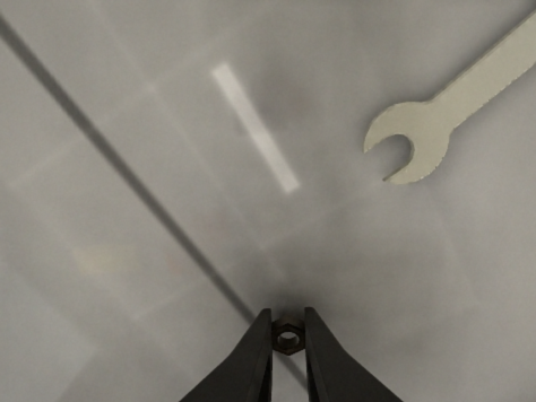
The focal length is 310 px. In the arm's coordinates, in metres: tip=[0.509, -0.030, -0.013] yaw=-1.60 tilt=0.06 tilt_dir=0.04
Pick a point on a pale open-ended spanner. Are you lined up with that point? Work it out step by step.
Pale open-ended spanner: at (530, 42)
Spot straight below the gripper: (288, 312)
Error right in the image ≈ 0.066 m
Error up in the image ≈ 0.087 m
Image right, in the arm's axes = (cos(yaw), sin(yaw)) = (cos(-1.60), sin(-1.60)) = (-0.029, -1.000)
Image up, in the arm's axes = (-sin(yaw), cos(yaw)) = (1.000, -0.029)
Move = error right × image right + error up × image up = 0.066 × (-0.029, -1.000) + 0.087 × (1.000, -0.029) = (0.085, -0.069) m
New position = tip + move = (0.509, -0.030) + (0.085, -0.069) = (0.594, -0.099) m
Distance to move = √(0.085² + (-0.069)²) = 0.109 m
Lined up (within 0.02 m)? 0.109 ≥ 0.02, so no
